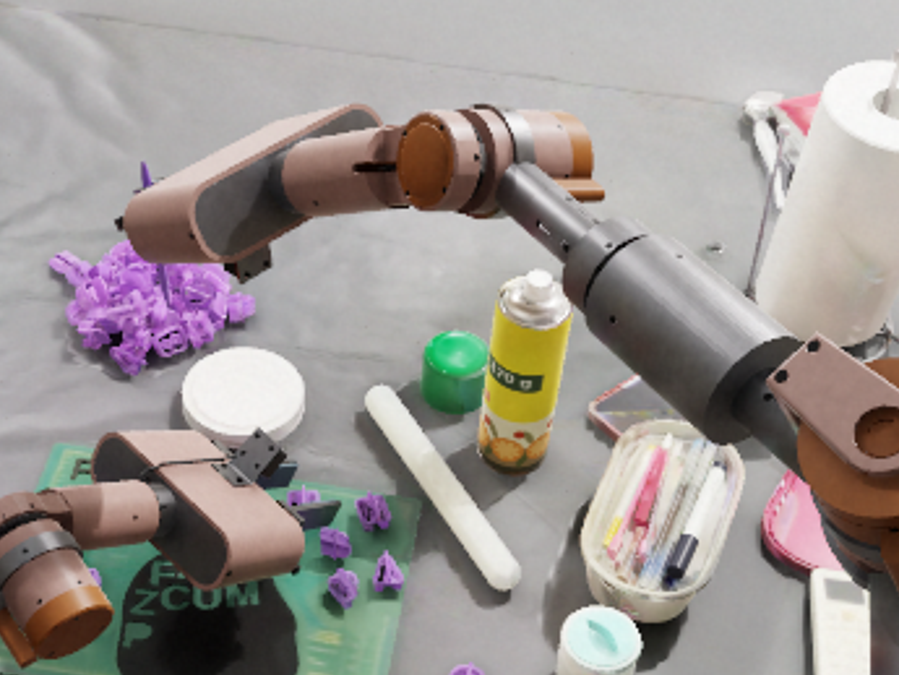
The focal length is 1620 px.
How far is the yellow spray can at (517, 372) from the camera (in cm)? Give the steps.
Physical size ~ 5.6 cm
Endpoints: (487, 368), (559, 378)
Size in the image = sqrt((559 - 487)**2 + (378 - 368)**2) = 73 px
Depth = focal length * physical size / size in the image = 1620 * 5.6 / 73 = 124.3 cm
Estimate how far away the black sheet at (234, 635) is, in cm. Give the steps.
Physical size ~ 13.0 cm
Endpoints: (122, 621), (296, 644)
Size in the image = sqrt((296 - 122)**2 + (644 - 621)**2) = 176 px
Depth = focal length * physical size / size in the image = 1620 * 13.0 / 176 = 119.7 cm
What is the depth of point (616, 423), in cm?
134.8
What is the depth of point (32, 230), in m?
1.480
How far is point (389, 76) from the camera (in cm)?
166.1
